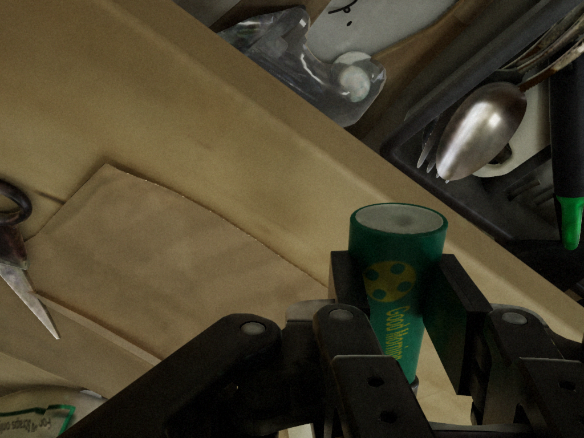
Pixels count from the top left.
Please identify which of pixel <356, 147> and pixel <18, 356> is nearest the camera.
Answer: pixel <356, 147>
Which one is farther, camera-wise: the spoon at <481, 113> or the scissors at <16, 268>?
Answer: the spoon
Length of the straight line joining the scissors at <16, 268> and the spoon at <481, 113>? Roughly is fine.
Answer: 31 cm
